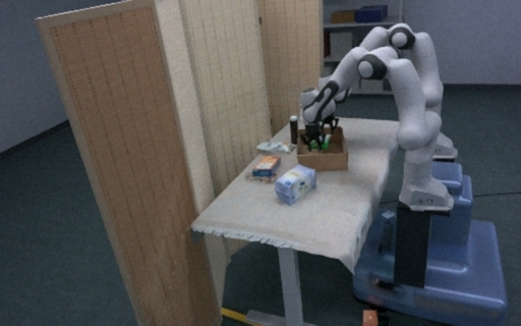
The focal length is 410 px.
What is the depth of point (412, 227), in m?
1.821
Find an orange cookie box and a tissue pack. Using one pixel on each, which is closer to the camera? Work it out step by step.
Orange cookie box: pixel (268, 166), depth ≈ 215.9 cm
Tissue pack: pixel (291, 186), depth ≈ 188.9 cm
Comparison: 188.9 < 215.9
Closer: tissue pack
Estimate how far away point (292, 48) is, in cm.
282.6
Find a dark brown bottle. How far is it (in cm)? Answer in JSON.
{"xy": [294, 124], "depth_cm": 244.9}
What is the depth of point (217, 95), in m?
2.288
